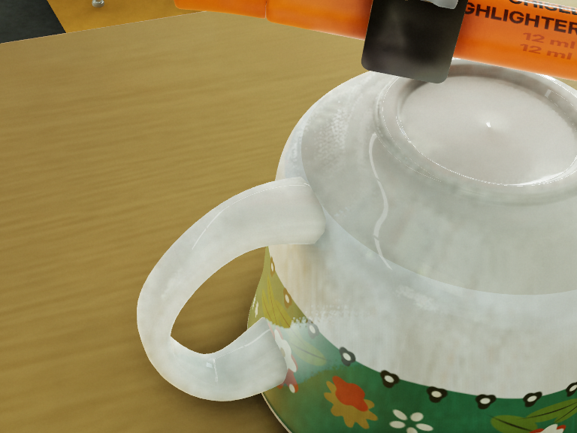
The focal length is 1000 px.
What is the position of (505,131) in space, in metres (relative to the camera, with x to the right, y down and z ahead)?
(0.057, -0.022, 0.263)

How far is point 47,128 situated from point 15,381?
124 millimetres

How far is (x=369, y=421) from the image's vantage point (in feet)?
0.883

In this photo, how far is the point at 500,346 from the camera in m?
0.240

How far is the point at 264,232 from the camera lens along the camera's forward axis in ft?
0.810

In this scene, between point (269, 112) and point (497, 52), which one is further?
point (269, 112)

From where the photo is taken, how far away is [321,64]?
0.440 metres

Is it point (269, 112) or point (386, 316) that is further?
point (269, 112)

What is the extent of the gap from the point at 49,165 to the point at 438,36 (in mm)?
185

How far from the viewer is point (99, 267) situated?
0.338 meters

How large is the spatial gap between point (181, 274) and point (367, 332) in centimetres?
4.9

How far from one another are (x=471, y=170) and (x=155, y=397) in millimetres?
119

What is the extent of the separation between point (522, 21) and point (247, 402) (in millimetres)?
138

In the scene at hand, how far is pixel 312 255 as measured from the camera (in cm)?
25.4

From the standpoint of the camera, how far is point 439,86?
27.6 cm

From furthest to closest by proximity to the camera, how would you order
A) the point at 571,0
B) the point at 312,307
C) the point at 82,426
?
the point at 571,0 → the point at 82,426 → the point at 312,307

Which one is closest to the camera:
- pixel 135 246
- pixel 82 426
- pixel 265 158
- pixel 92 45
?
pixel 82 426

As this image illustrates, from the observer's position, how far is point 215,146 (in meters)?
0.391

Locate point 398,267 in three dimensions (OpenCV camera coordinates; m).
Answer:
(0.027, 0.012, 0.240)

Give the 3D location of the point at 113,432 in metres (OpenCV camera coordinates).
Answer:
(-0.051, 0.063, 0.290)

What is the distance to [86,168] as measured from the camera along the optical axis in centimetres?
37.4

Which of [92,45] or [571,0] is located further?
[571,0]

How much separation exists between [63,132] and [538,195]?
0.211 meters
